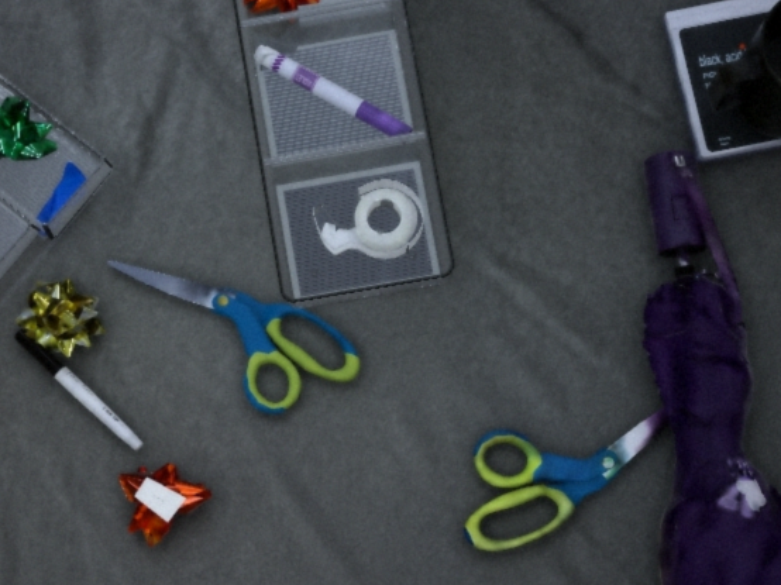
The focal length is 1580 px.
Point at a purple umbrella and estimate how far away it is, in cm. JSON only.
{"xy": [725, 573], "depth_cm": 108.4}
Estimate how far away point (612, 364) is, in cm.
118.6
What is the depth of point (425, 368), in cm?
119.7
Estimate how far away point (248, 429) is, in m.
1.199
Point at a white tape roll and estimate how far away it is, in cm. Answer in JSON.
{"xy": [347, 238], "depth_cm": 121.5}
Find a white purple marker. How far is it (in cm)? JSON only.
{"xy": [285, 68], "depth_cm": 123.3}
